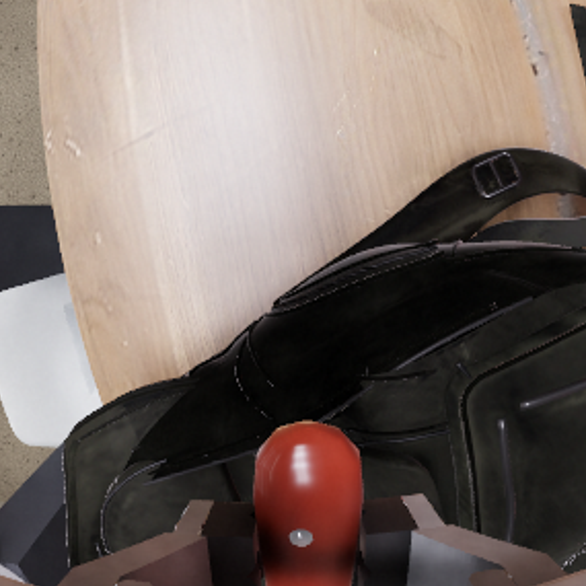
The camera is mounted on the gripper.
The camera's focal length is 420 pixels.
Q1. Range to the surface at (385, 97)? Use a full sentence.
A1. Along the camera's viewing axis, the surface at (385, 97) is 29.7 cm out.

Q2. What's the depth to the surface at (206, 404)? Use a full sentence.
A2. The surface at (206, 404) appears at a camera distance of 23.1 cm.

Q3. Given the surface at (46, 515) and the surface at (554, 138), return the one farther from the camera. Use a full sentence.
A3. Measured from the camera, the farther of the surface at (46, 515) and the surface at (554, 138) is the surface at (46, 515).

Q4. Between the surface at (221, 237) and the surface at (360, 432), which is further from where the shot was taken? Use a full sentence.
A4. In this photo, of the surface at (360, 432) and the surface at (221, 237), the more distant one is the surface at (221, 237).

Q5. How far is the surface at (161, 513) from where the picture was taken? Use a full sentence.
A5. The distance from the camera to the surface at (161, 513) is 22.7 cm.

Q6. For the log: distance between the surface at (46, 515) and the surface at (554, 138)? Use a full sentence.
A6. The real-world distance between the surface at (46, 515) and the surface at (554, 138) is approximately 83.9 cm.

